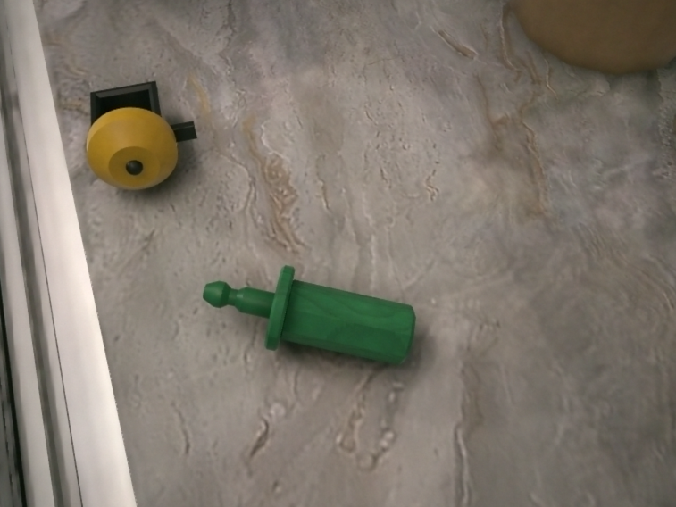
Work out which of the spot at (227, 409) and the spot at (92, 218) is closer to the camera. The spot at (227, 409)
Would you say the grip located at (345, 334) lies more than 10 centimeters from where the camera is? Write 1 for yes and 0 for no. 1
I want to know how far the bell located at (137, 120) is from the camera. 26.7 centimeters
